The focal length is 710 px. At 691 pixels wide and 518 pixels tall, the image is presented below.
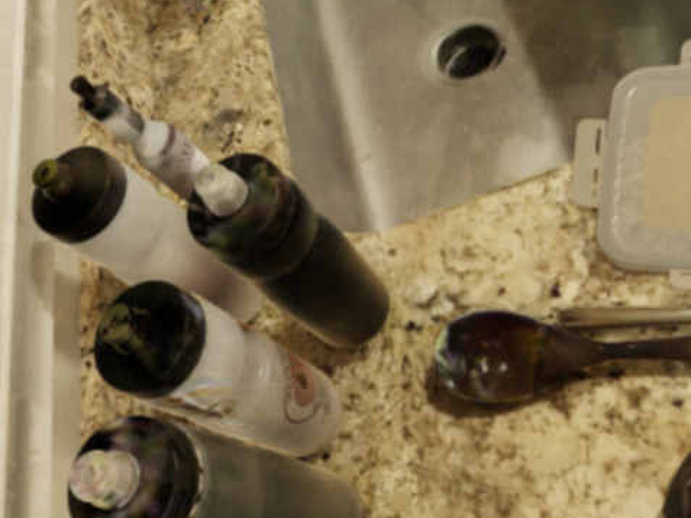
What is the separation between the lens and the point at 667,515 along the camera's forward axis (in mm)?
146

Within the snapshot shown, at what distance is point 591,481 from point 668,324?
0.395 ft

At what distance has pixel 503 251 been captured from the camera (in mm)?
567

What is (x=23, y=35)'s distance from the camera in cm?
60.2

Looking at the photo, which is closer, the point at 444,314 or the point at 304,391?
the point at 304,391

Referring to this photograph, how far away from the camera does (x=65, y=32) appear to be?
2.333 feet

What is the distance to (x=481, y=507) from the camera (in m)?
0.496

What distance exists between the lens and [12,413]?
17.58 inches

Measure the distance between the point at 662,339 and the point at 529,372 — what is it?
0.093 metres

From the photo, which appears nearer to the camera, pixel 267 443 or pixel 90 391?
pixel 267 443

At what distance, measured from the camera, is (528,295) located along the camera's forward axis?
54.5 centimetres

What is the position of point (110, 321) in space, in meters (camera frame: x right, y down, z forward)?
(-0.126, 0.034, 0.377)

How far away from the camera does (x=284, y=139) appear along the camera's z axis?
72.2 centimetres

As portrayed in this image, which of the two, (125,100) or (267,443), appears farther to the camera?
(125,100)

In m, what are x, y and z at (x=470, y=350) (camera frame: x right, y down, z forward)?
(0.094, 0.069, 0.531)

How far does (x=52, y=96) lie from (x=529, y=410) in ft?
1.552

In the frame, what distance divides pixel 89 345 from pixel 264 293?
0.170 meters
